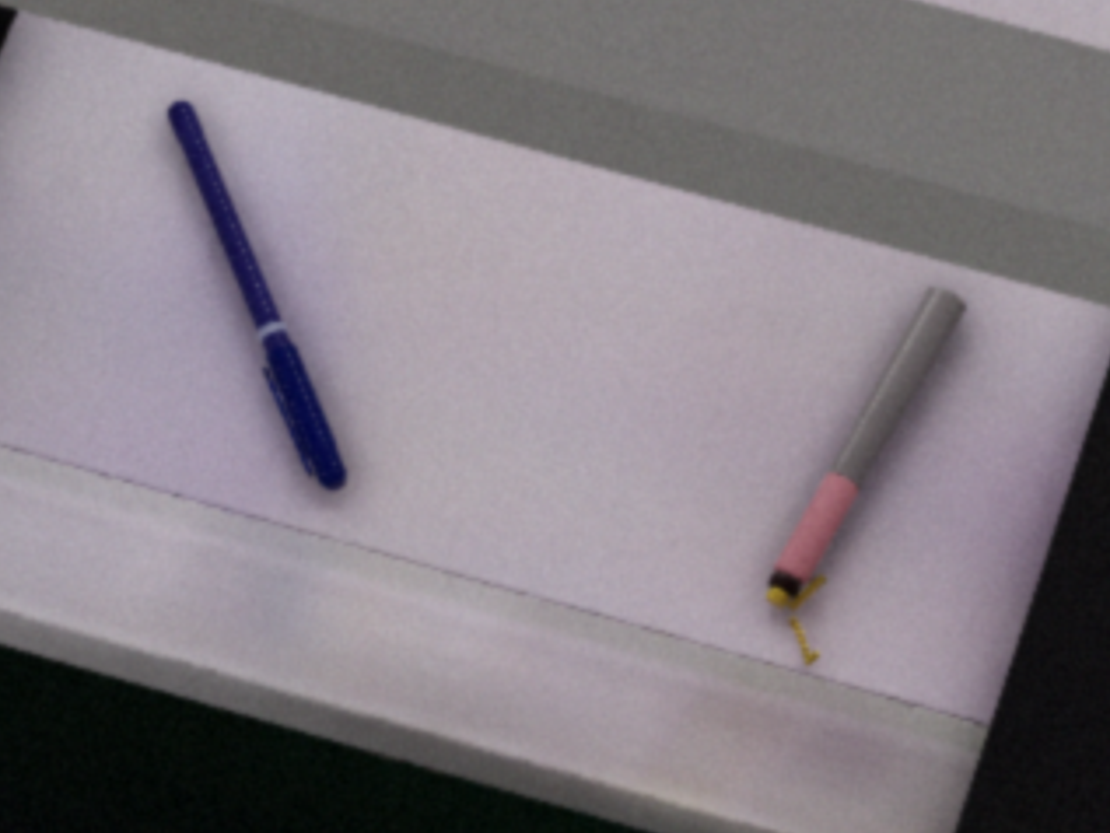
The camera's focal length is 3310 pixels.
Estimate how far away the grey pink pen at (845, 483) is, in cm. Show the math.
Physical span ~ 11.6 cm
Endpoints: (782, 608), (945, 290)
Span in the image = sqrt((945 - 782)**2 + (608 - 290)**2) = 357 px
Depth = focal length * physical span / span in the image = 3310 * 11.6 / 357 = 107.6 cm
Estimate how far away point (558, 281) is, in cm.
106.6
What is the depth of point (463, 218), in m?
1.074
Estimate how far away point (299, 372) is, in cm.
104.0
